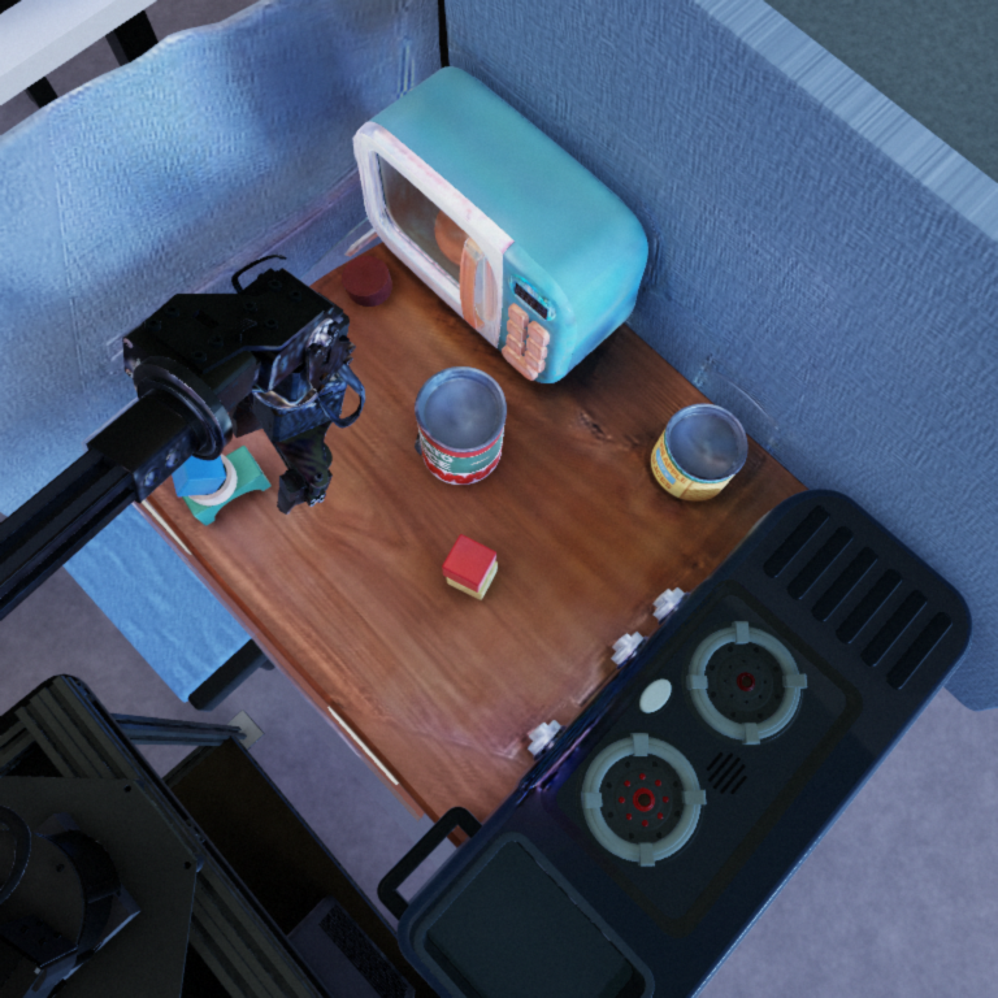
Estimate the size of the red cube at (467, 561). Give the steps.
Real span ≈ 3.2 cm
Opposite edges: (449, 553), (488, 572)
Span in pixels = √((488 - 449)² + (572 - 553)²) = 43 px
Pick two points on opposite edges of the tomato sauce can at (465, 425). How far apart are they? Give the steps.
Real span ≈ 6.3 cm
Opposite edges: (418, 425), (503, 425)
Span in pixels = 503 - 418 = 85 px
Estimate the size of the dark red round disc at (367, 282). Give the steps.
Real span ≈ 4.6 cm
Opposite edges: (357, 257), (376, 305)
Span in pixels = √((376 - 357)² + (305 - 257)²) = 52 px
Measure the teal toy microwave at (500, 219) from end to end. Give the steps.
Real span ≈ 23.7 cm
Opposite edges: (383, 109), (615, 328)
Span in pixels = √((615 - 383)² + (328 - 109)²) = 319 px
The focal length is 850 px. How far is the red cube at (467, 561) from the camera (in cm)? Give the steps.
Distance from the camera = focal length · real span / span in pixels = 850 · 3.2 / 43 = 63.3 cm
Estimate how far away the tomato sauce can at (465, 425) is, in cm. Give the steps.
Distance from the camera = focal length · real span / span in pixels = 850 · 6.3 / 85 = 63.0 cm
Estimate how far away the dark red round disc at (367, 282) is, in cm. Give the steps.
Distance from the camera = focal length · real span / span in pixels = 850 · 4.6 / 52 = 75.2 cm
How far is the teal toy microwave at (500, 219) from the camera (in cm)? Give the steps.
Distance from the camera = focal length · real span / span in pixels = 850 · 23.7 / 319 = 63.2 cm
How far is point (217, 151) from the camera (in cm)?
77.1
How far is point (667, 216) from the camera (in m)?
0.606
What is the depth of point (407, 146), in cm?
61.5
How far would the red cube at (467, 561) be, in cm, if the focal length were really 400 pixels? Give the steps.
Distance from the camera = focal length · real span / span in pixels = 400 · 3.2 / 43 = 29.8 cm
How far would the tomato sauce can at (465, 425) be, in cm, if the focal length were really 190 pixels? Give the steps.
Distance from the camera = focal length · real span / span in pixels = 190 · 6.3 / 85 = 14.1 cm
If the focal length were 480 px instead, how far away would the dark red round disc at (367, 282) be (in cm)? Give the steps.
Distance from the camera = focal length · real span / span in pixels = 480 · 4.6 / 52 = 42.5 cm
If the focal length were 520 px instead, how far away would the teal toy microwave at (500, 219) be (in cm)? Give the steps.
Distance from the camera = focal length · real span / span in pixels = 520 · 23.7 / 319 = 38.6 cm
